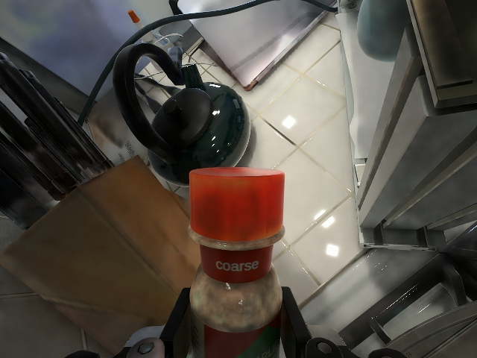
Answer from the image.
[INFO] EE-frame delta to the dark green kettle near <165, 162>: 11 cm left, then 9 cm up, then 22 cm forward
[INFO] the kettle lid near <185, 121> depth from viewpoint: 33 cm
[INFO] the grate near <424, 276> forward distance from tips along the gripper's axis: 12 cm
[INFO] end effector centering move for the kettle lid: 8 cm left, then 15 cm up
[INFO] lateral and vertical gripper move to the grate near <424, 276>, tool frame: 21 cm right, then 5 cm down
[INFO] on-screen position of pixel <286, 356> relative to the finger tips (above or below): below
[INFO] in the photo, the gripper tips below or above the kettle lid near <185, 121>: below
